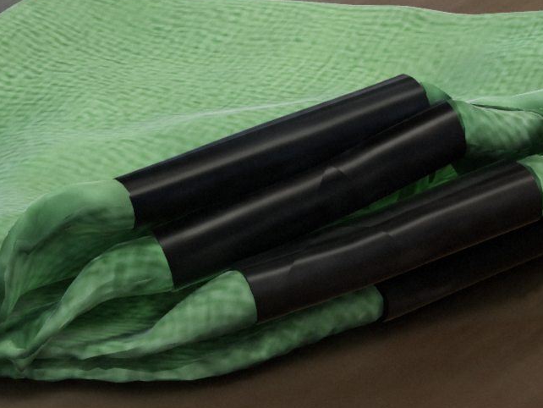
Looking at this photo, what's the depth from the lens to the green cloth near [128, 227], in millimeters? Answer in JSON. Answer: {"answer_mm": 305}
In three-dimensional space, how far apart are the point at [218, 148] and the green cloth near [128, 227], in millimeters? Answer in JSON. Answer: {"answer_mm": 18}
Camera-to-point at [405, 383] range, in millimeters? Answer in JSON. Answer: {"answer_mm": 308}
